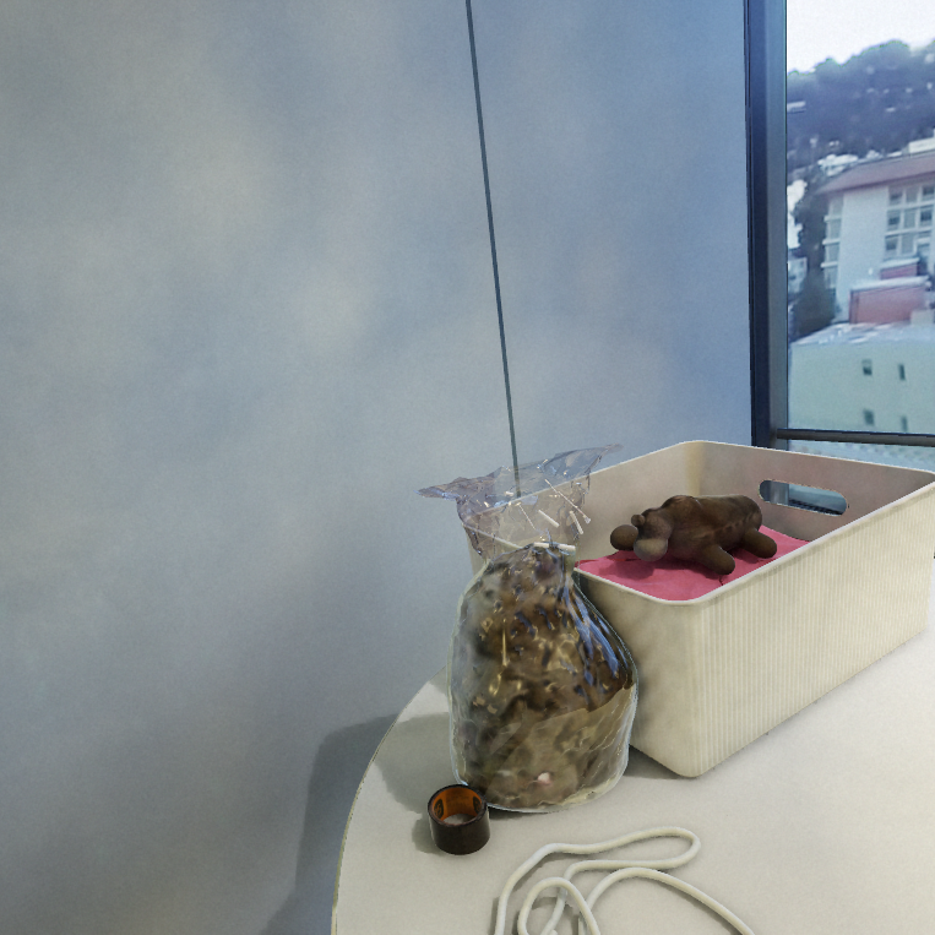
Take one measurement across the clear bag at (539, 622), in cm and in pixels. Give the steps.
Actual span: about 26.7 cm
Edge pixels: (517, 464), (566, 808)
Span in pixels = sqrt((566 - 517)^2 + (808 - 464)^2) = 347 px
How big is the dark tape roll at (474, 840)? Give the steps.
Actual span: about 4.5 cm
Edge pixels: (430, 823), (488, 815)
Span in pixels = sqrt((488 - 430)^2 + (823 - 815)^2) = 59 px
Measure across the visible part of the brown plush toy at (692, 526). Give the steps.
Actual span: about 6.7 cm
Edge pixels: (692, 496), (693, 561)
Span in pixels = sqrt((693 - 692)^2 + (561 - 496)^2) = 65 px
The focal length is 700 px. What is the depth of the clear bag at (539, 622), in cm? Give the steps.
Distance from the camera = focal length * actual span / span in pixels = 700 * 26.7 / 347 = 53.9 cm
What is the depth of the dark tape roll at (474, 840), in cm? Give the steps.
Distance from the camera = focal length * actual span / span in pixels = 700 * 4.5 / 59 = 53.4 cm
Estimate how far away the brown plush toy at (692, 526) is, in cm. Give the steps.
Distance from the camera = focal length * actual span / span in pixels = 700 * 6.7 / 65 = 72.2 cm
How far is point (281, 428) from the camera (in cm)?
87.8
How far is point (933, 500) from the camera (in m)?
0.656
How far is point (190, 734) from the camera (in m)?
0.834
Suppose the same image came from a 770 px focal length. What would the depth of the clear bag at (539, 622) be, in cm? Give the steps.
Distance from the camera = focal length * actual span / span in pixels = 770 * 26.7 / 347 = 59.2 cm
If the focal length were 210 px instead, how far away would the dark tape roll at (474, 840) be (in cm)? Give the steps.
Distance from the camera = focal length * actual span / span in pixels = 210 * 4.5 / 59 = 16.0 cm
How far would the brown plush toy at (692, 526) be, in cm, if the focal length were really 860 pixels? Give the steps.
Distance from the camera = focal length * actual span / span in pixels = 860 * 6.7 / 65 = 88.6 cm
